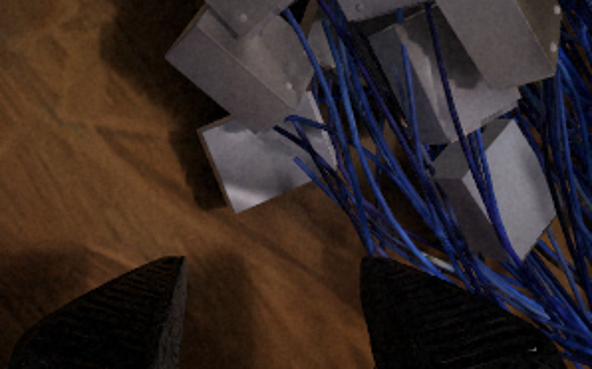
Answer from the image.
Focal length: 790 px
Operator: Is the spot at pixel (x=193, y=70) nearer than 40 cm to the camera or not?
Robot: yes
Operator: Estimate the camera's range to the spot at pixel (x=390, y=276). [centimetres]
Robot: Depth: 17.8 cm.
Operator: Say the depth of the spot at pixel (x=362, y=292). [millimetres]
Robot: I'd say 192 mm.
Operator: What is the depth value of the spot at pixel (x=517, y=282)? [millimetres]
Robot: About 237 mm.
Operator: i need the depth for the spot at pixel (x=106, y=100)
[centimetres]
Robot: Depth: 22.4 cm.
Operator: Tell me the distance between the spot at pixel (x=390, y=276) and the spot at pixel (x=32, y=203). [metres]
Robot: About 0.107 m, straight-line.
